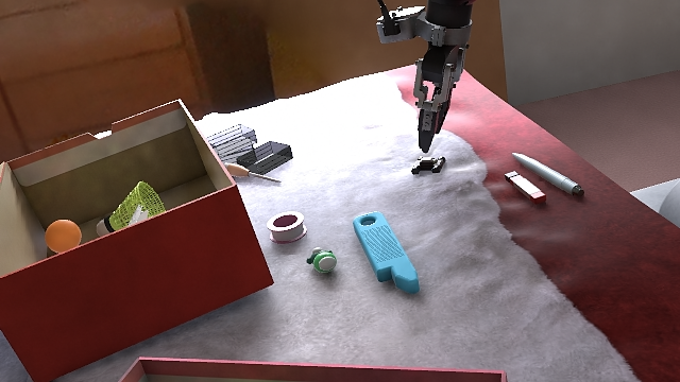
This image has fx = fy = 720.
- Which is further into the scene, the pink spool or the smoky tray located at <269, 159>?
- the smoky tray
- 23mm wide hole, the pink spool pass or not
Return a boolean.
- false
- what is distance of the orange ball to the camera
Answer in mm.
- ~824mm
